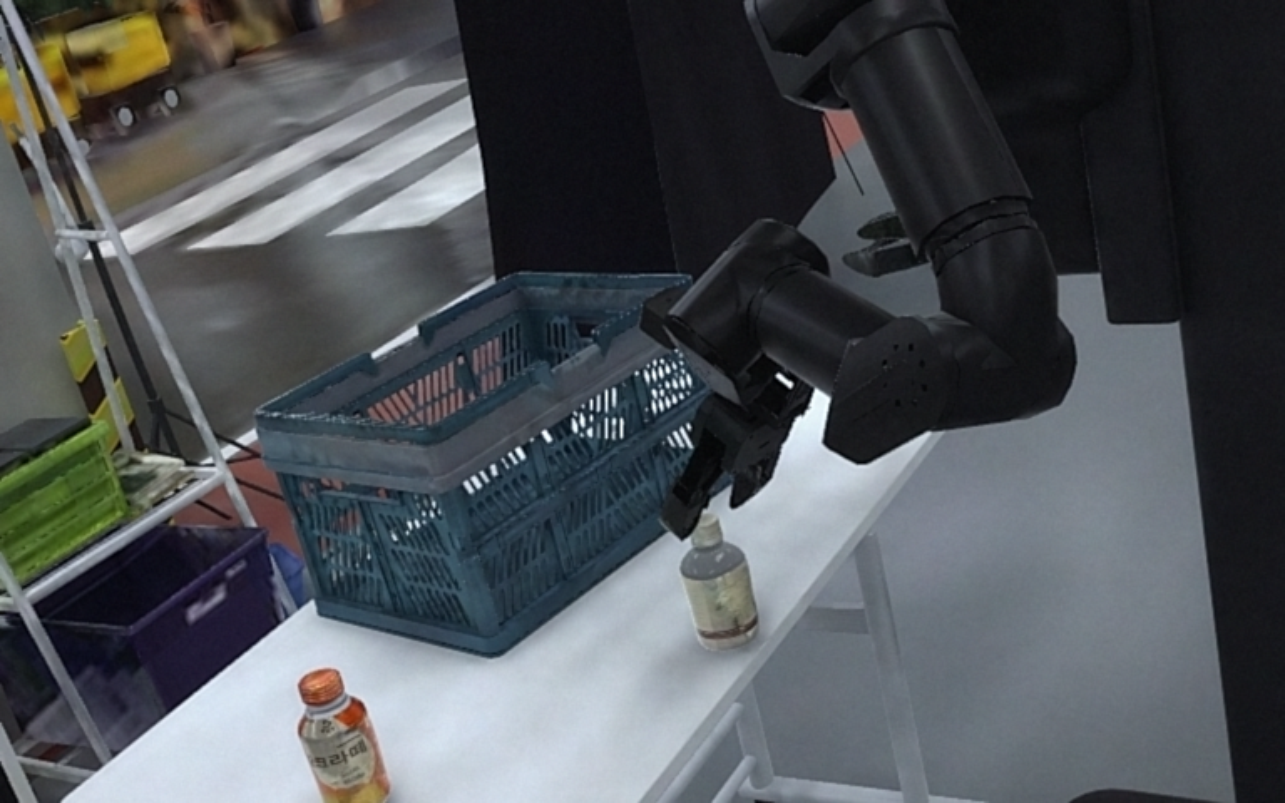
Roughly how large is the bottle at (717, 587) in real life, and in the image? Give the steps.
True span ~ 10.6 cm
Edge pixels: (709, 545), (730, 650)
Apparent span = sqrt((730 - 709)**2 + (650 - 545)**2) = 107 px
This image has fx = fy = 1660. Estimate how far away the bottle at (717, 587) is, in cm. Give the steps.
Distance from the camera = focal length * true span / apparent span = 1660 * 10.6 / 107 = 164.4 cm
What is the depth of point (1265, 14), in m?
1.196
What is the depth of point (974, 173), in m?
1.075
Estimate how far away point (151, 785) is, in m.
1.607
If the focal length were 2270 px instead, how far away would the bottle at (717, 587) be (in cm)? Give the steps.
Distance from the camera = focal length * true span / apparent span = 2270 * 10.6 / 107 = 224.9 cm
